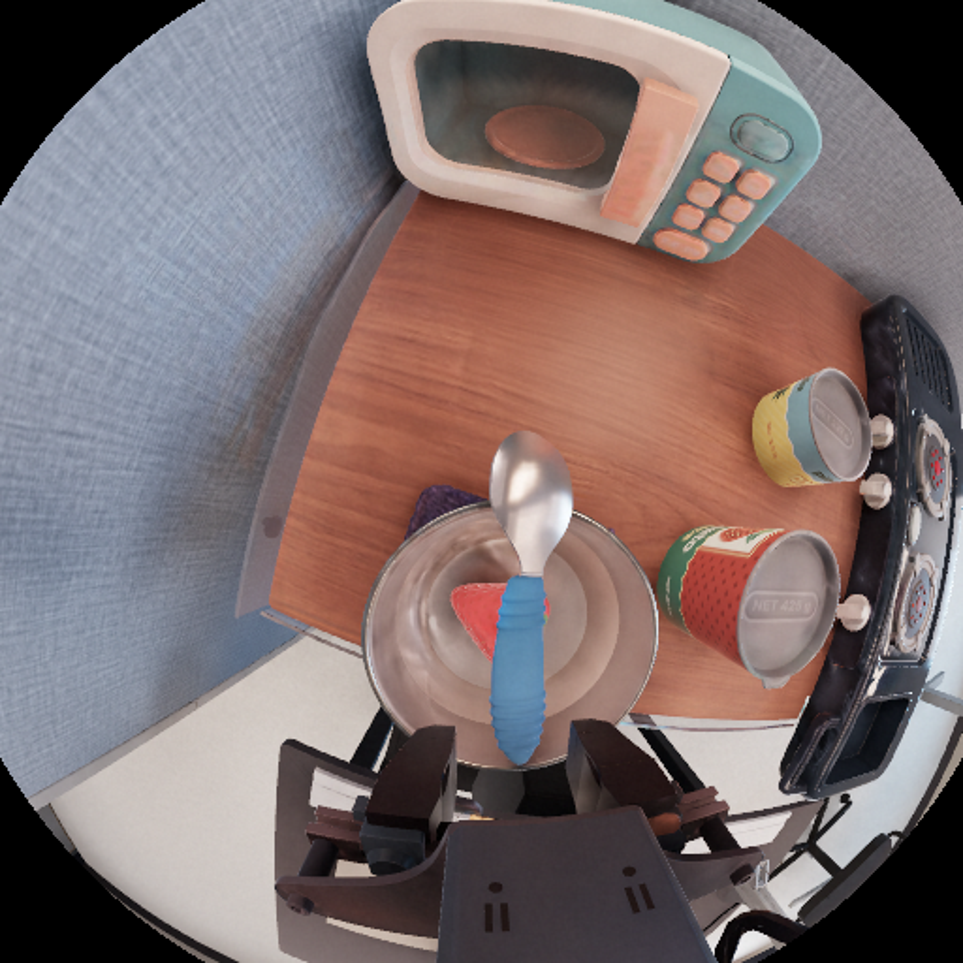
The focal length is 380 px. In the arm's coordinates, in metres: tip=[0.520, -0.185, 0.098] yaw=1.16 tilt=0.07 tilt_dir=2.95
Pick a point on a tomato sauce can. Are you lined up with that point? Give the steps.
Tomato sauce can: at (721, 591)
Going straight down, the gripper lands at: (507, 701)
Gap right in the picture ≈ 0.089 m
Gap up in the picture ≈ 0.040 m
Picture right, in the arm's axes = (cos(yaw), sin(yaw)) = (cos(1.16), sin(1.16)) = (0.399, 0.917)
Picture up, in the arm's axes = (-sin(yaw), cos(yaw)) = (-0.917, 0.399)
Move = gap right × picture right + gap up × picture up = 0.089 × (0.399, 0.917) + 0.040 × (-0.917, 0.399) = (-0.001, 0.098) m
New position = tip + move = (0.520, -0.185) + (-0.001, 0.098) = (0.519, -0.087) m
Length of the move = √((-0.001)² + 0.098²) = 0.098 m
Lined up (within 0.02 m)? 0.098 ≥ 0.02, so no
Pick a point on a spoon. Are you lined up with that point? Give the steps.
Spoon: at (540, 474)
Going straight down, the gripper lands at: (507, 701)
Gap right in the picture ≈ 0.011 m
Gap up in the picture ≈ 0.088 m
Picture right, in the arm's axes = (cos(yaw), sin(yaw)) = (cos(1.16), sin(1.16)) = (0.399, 0.917)
Picture up, in the arm's axes = (-sin(yaw), cos(yaw)) = (-0.917, 0.399)
Move = gap right × picture right + gap up × picture up = 0.011 × (0.399, 0.917) + 0.088 × (-0.917, 0.399) = (-0.076, 0.045) m
New position = tip + move = (0.520, -0.185) + (-0.076, 0.045) = (0.444, -0.140) m
Length of the move = √((-0.076)² + 0.045²) = 0.088 m
Lined up (within 0.02 m)? 0.088 ≥ 0.02, so no
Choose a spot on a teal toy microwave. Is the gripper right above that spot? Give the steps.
Teal toy microwave: at (619, 108)
Going straight down, the gripper lands at: (507, 701)
Gap right in the picture ≈ 0.060 m
Gap up in the picture ≈ 0.268 m
Picture right, in the arm's axes = (cos(yaw), sin(yaw)) = (cos(1.16), sin(1.16)) = (0.399, 0.917)
Picture up, in the arm's axes = (-sin(yaw), cos(yaw)) = (-0.917, 0.399)
Move = gap right × picture right + gap up × picture up = 0.060 × (0.399, 0.917) + 0.268 × (-0.917, 0.399) = (-0.222, 0.162) m
New position = tip + move = (0.520, -0.185) + (-0.222, 0.162) = (0.298, -0.023) m
Length of the move = √((-0.222)² + 0.162²) = 0.275 m
Lined up (within 0.02 m)? 0.275 ≥ 0.02, so no
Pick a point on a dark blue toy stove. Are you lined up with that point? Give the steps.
Dark blue toy stove: at (901, 491)
Going straight down, the gripper lands at: (507, 701)
Gap right in the picture ≈ 0.296 m
Gap up in the picture ≈ 0.080 m
Picture right, in the arm's axes = (cos(yaw), sin(yaw)) = (cos(1.16), sin(1.16)) = (0.399, 0.917)
Picture up, in the arm's axes = (-sin(yaw), cos(yaw)) = (-0.917, 0.399)
Move = gap right × picture right + gap up × picture up = 0.296 × (0.399, 0.917) + 0.080 × (-0.917, 0.399) = (0.045, 0.303) m
New position = tip + move = (0.520, -0.185) + (0.045, 0.303) = (0.565, 0.118) m
Length of the move = √(0.045² + 0.303²) = 0.306 m
Lined up (within 0.02 m)? 0.306 ≥ 0.02, so no
